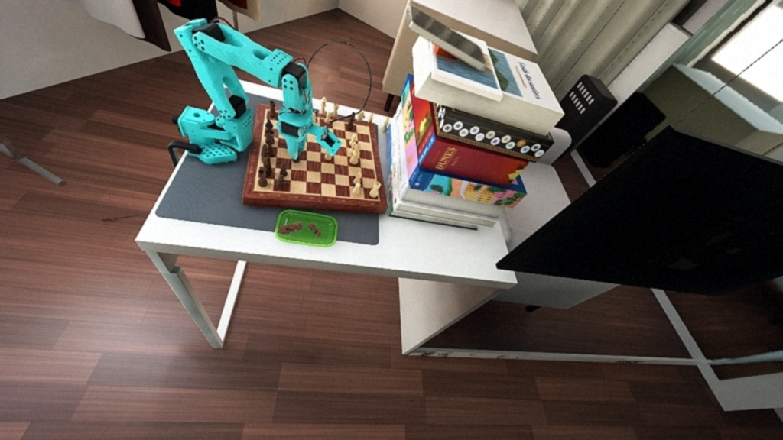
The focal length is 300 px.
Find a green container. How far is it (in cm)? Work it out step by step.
Position in the image: (324, 226)
Edge pixels: (276, 224), (337, 233)
Apparent size = sqrt((337 - 276)**2 + (233 - 224)**2) = 62 px
Physical size ~ 11.3 cm
Distance = focal length * physical size / apparent size = 300 * 11.3 / 62 = 54.7 cm
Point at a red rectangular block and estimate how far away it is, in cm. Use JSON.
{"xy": [433, 152], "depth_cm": 51.9}
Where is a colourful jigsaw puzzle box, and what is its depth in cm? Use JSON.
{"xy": [489, 195], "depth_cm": 60.2}
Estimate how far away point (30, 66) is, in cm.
136.7
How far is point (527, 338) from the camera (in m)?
1.45
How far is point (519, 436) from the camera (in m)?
1.18
